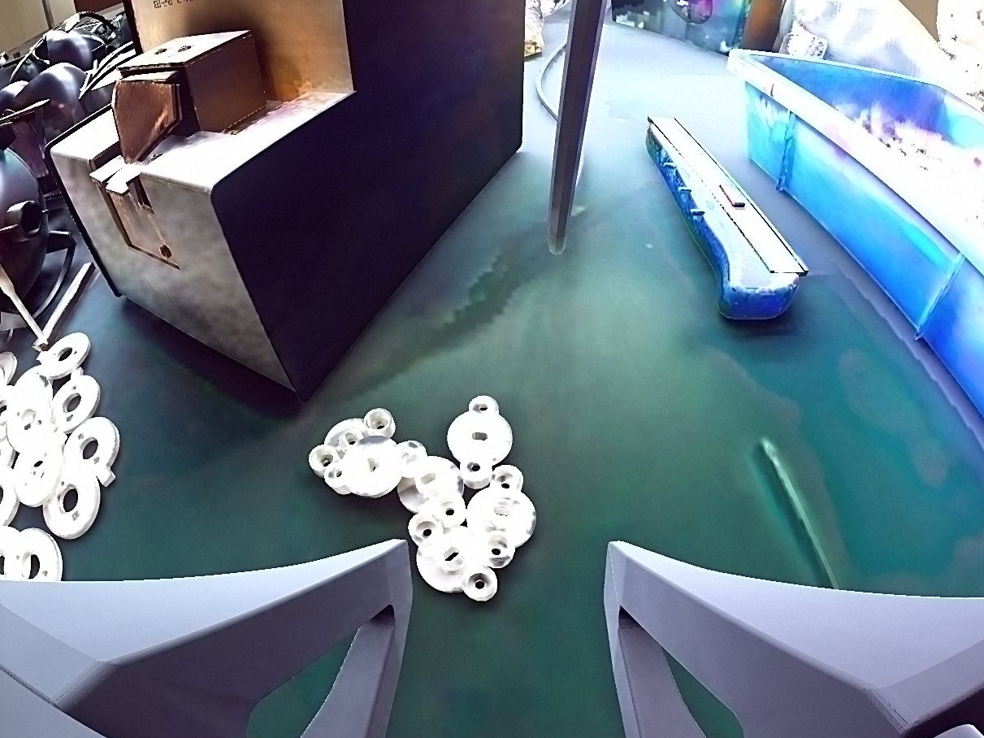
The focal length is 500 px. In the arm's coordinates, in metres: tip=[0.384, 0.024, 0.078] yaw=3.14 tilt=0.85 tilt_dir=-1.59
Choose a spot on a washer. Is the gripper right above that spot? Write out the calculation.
Washer: pixel (86, 406)
Going straight down, the gripper lands at: (507, 603)
Offset right in the picture ≈ -0.161 m
Offset up in the picture ≈ 0.045 m
Picture right, in the arm's axes = (cos(yaw), sin(yaw)) = (cos(3.14), sin(3.14)) = (-1.000, 0.002)
Picture up, in the arm's axes = (-sin(yaw), cos(yaw)) = (-0.002, -1.000)
Move = offset right × picture right + offset up × picture up = -0.161 × (-1.000, 0.002) + 0.045 × (-0.002, -1.000) = (0.161, -0.045) m
Target = tip + move = (0.384, 0.024) + (0.161, -0.045) = (0.545, -0.021) m
Distance to move = √(0.161² + (-0.045)²) = 0.167 m
Lined up (within 0.02 m)? 0.167 ≥ 0.02, so no
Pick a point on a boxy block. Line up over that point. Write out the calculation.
Boxy block: pixel (269, 243)
Going straight down, the gripper lands at: (507, 603)
Offset right in the picture ≈ -0.061 m
Offset up in the picture ≈ 0.067 m
Picture right, in the arm's axes = (cos(yaw), sin(yaw)) = (cos(3.14), sin(3.14)) = (-1.000, 0.002)
Picture up, in the arm's axes = (-sin(yaw), cos(yaw)) = (-0.002, -1.000)
Move = offset right × picture right + offset up × picture up = -0.061 × (-1.000, 0.002) + 0.067 × (-0.002, -1.000) = (0.061, -0.067) m
Target = tip + move = (0.384, 0.024) + (0.061, -0.067) = (0.445, -0.043) m
Distance to move = √(0.061² + (-0.067)²) = 0.091 m
Lined up before the move (within 0.02 m)? 0.091 ≥ 0.02, so no
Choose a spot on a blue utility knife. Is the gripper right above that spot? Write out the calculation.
Blue utility knife: pixel (718, 212)
Going straight down, the gripper lands at: (507, 603)
Offset right in the picture ≈ 0.090 m
Offset up in the picture ≈ 0.148 m
Picture right, in the arm's axes = (cos(yaw), sin(yaw)) = (cos(3.14), sin(3.14)) = (-1.000, 0.002)
Picture up, in the arm's axes = (-sin(yaw), cos(yaw)) = (-0.002, -1.000)
Move = offset right × picture right + offset up × picture up = 0.090 × (-1.000, 0.002) + 0.148 × (-0.002, -1.000) = (-0.090, -0.148) m
Target = tip + move = (0.384, 0.024) + (-0.090, -0.148) = (0.294, -0.124) m
Distance to move = √((-0.090)² + (-0.148)²) = 0.173 m
Lined up (within 0.02 m)? 0.173 ≥ 0.02, so no
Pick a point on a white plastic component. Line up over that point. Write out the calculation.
White plastic component: pixel (359, 472)
Going straight down, the gripper lands at: (507, 603)
Offset right in the picture ≈ -0.041 m
Offset up in the picture ≈ 0.032 m
Picture right, in the arm's axes = (cos(yaw), sin(yaw)) = (cos(3.14), sin(3.14)) = (-1.000, 0.002)
Picture up, in the arm's axes = (-sin(yaw), cos(yaw)) = (-0.002, -1.000)
Move = offset right × picture right + offset up × picture up = -0.041 × (-1.000, 0.002) + 0.032 × (-0.002, -1.000) = (0.041, -0.032) m
Target = tip + move = (0.384, 0.024) + (0.041, -0.032) = (0.425, -0.008) m
Distance to move = √(0.041² + (-0.032)²) = 0.052 m
Lined up before the move (within 0.02 m)? 0.052 ≥ 0.02, so no
